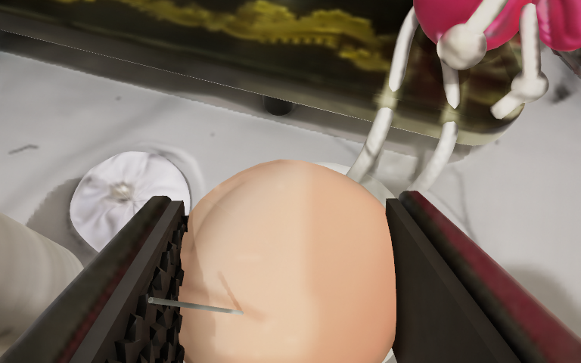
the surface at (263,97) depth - 23 cm
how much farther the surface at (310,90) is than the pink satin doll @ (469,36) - 3 cm
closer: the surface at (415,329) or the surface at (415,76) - The surface at (415,329)
